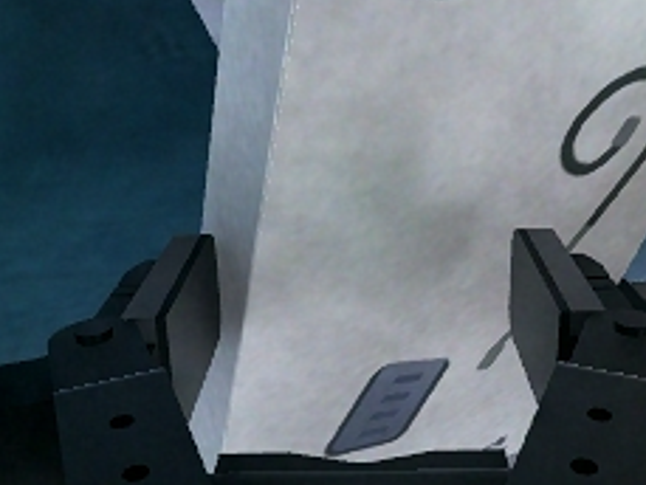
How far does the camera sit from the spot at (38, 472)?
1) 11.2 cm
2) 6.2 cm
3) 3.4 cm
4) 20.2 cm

1

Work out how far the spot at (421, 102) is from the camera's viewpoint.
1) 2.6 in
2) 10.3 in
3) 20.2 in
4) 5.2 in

4

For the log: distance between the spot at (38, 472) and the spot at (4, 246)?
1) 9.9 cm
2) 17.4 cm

2

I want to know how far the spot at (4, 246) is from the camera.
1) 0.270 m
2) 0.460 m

1

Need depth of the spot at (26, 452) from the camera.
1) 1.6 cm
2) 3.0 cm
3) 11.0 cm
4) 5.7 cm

3

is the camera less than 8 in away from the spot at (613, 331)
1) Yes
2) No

1

